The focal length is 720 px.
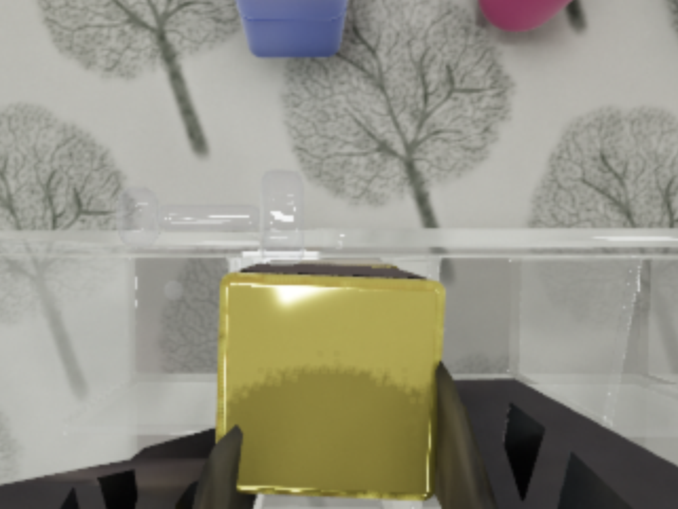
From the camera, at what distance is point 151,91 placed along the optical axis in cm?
16.3

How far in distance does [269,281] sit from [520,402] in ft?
0.09

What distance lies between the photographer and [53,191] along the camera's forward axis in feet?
0.53

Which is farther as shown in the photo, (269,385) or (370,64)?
(370,64)

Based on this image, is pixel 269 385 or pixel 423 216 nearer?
pixel 269 385

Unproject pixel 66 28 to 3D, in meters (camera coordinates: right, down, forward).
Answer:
(-0.061, -0.051, 0.162)

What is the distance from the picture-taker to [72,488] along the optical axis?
6.1cm

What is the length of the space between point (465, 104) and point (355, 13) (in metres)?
0.03

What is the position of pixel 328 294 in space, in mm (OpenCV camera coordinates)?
(-1, 4, 67)

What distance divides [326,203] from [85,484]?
0.11m

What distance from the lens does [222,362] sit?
0.07m

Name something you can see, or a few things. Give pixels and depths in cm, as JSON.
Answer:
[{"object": "blue pink gradient lipstick", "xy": [324, 45], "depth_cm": 15.4}]

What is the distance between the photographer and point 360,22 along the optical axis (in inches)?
6.52

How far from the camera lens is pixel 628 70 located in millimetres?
169

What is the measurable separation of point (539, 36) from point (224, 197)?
79mm

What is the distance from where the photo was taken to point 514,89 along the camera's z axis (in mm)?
167

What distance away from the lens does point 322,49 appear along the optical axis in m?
0.16
